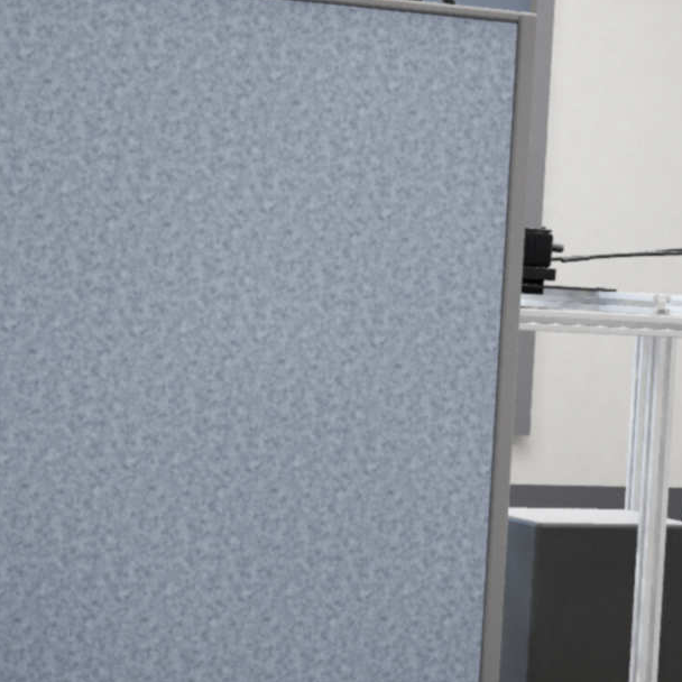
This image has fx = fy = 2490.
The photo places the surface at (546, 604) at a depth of 2.66 metres.
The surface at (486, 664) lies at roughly 2.14 metres from the camera.
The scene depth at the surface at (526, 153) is 2.13 metres.
